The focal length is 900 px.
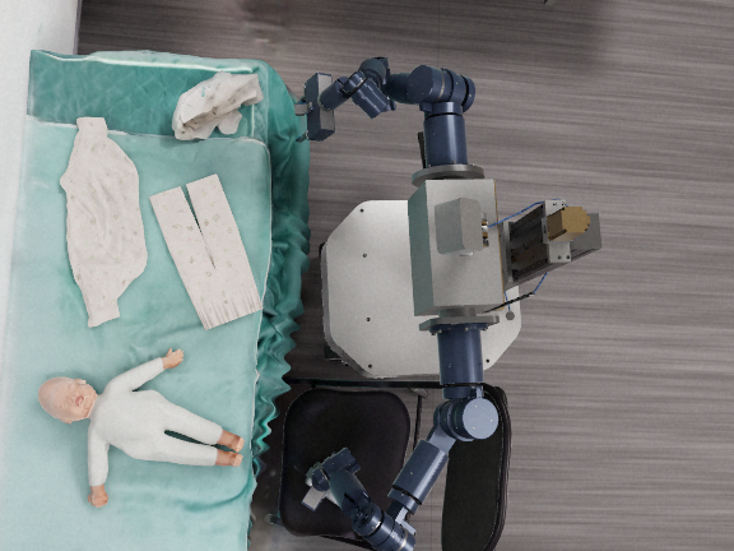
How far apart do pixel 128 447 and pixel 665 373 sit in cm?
197.1

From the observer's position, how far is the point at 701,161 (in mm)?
3406

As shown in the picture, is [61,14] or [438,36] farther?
[438,36]

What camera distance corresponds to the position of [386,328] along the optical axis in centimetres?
269.8

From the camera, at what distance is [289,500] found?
2.55 metres

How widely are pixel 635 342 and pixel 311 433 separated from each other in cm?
132.0

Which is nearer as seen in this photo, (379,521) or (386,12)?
(379,521)

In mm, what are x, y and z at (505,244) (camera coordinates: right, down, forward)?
(341, -77, 2218)

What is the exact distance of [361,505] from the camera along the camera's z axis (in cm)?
204.1

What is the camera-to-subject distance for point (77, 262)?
2.31 metres

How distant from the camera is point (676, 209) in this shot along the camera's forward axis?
3.36 metres

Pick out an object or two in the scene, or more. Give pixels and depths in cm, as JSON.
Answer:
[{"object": "baby doll", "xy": [114, 421], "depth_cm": 217.9}, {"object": "crumpled baby garment", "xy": [208, 103], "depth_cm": 238.2}, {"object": "printed baby jacket", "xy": [106, 212], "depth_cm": 234.3}, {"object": "white printed baby trousers", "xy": [198, 258], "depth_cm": 236.5}]

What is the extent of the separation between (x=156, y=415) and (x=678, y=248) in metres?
2.06

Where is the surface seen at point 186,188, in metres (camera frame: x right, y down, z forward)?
(-0.484, -0.234, 2.402)

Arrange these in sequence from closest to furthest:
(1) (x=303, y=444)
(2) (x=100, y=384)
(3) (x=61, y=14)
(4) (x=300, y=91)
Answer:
1. (2) (x=100, y=384)
2. (1) (x=303, y=444)
3. (3) (x=61, y=14)
4. (4) (x=300, y=91)

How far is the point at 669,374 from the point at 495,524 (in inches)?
50.04

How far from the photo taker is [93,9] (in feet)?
10.19

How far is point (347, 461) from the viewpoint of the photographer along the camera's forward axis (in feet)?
7.34
